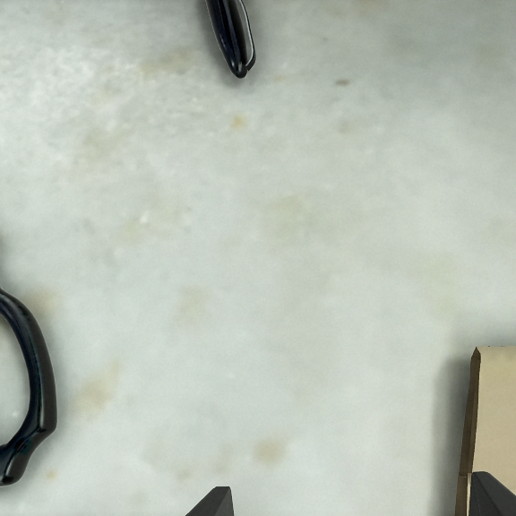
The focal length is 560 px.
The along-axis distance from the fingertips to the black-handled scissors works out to 6.3 centimeters.
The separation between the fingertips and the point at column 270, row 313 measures 10.5 centimeters.
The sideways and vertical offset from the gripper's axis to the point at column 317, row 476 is 0.9 centimeters to the left and 5.0 centimeters down.
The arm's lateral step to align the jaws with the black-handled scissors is 10.7 centimeters to the left.
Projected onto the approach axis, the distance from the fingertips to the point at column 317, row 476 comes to 6.5 centimeters.
